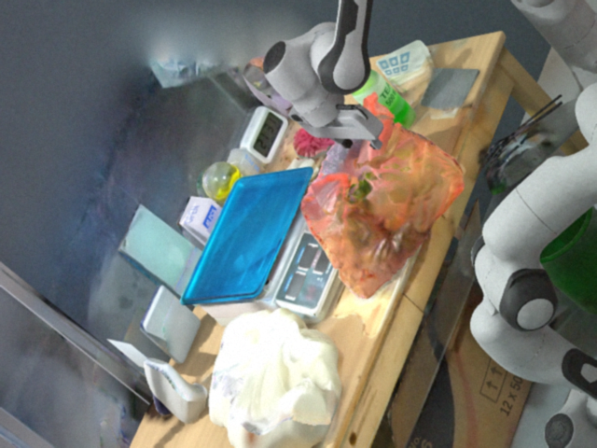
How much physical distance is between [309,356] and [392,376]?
0.212 m

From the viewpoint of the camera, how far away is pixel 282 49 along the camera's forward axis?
12.092ft

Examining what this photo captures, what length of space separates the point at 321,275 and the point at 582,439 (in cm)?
70.1

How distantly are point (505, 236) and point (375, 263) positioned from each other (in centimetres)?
59.2

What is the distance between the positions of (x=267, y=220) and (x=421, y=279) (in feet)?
1.226

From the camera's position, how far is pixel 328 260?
396.1cm

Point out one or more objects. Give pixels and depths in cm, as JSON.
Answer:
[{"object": "white code scanner", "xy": [183, 396], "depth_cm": 395.1}, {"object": "white rectangular panel", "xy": [174, 335], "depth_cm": 414.5}, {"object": "pale green rectangular slab", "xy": [166, 257], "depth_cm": 423.0}, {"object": "blue plastic tray", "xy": [257, 228], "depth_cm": 407.6}, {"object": "white digital clock", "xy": [258, 137], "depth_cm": 440.6}]

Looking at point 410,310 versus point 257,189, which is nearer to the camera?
point 410,310

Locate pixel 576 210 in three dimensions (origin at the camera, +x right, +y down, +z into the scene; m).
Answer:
(0.472, -0.023, 3.230)

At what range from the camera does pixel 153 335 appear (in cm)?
409.8

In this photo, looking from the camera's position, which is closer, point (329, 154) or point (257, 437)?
point (257, 437)

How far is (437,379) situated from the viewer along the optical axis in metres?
4.253

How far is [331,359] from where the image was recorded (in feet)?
12.198

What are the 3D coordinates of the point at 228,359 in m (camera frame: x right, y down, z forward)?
(-0.142, 0.273, 3.829)

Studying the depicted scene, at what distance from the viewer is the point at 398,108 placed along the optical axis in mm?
4108

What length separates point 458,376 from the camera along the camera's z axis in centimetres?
430.8

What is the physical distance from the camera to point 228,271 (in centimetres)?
405.0

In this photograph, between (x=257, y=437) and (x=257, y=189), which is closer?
(x=257, y=437)
